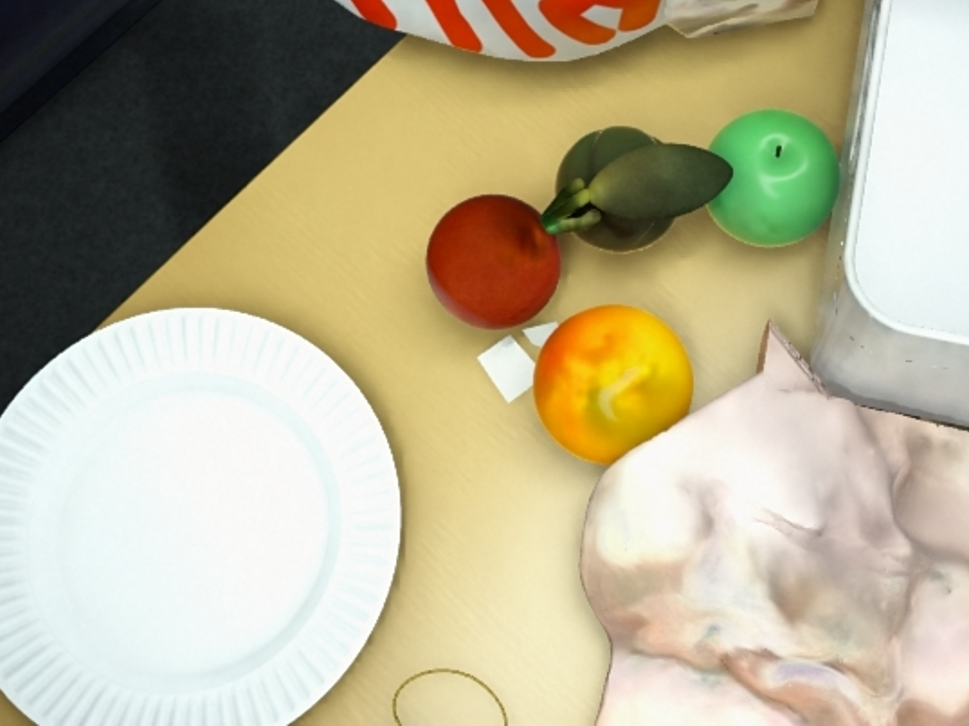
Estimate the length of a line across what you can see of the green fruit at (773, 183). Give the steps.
Physical size: about 7.4 cm
Edges: (771, 246), (776, 108)
Size in the image = sqrt((776 - 771)^2 + (246 - 108)^2) = 138 px
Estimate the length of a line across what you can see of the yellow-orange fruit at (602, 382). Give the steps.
Physical size: about 8.4 cm
Edges: (540, 421), (678, 337)
Size in the image = sqrt((678 - 540)^2 + (421 - 337)^2) = 162 px
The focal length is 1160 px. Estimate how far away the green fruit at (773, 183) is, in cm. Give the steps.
Distance = focal length * physical size / size in the image = 1160 * 7.4 / 138 = 62.2 cm
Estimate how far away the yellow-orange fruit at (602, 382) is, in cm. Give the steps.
Distance = focal length * physical size / size in the image = 1160 * 8.4 / 162 = 60.1 cm
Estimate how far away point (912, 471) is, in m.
0.603
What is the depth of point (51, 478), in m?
0.626
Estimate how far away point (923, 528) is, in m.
0.594
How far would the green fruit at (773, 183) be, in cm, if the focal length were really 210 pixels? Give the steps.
Distance = focal length * physical size / size in the image = 210 * 7.4 / 138 = 11.3 cm
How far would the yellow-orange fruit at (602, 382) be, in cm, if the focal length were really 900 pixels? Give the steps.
Distance = focal length * physical size / size in the image = 900 * 8.4 / 162 = 46.7 cm
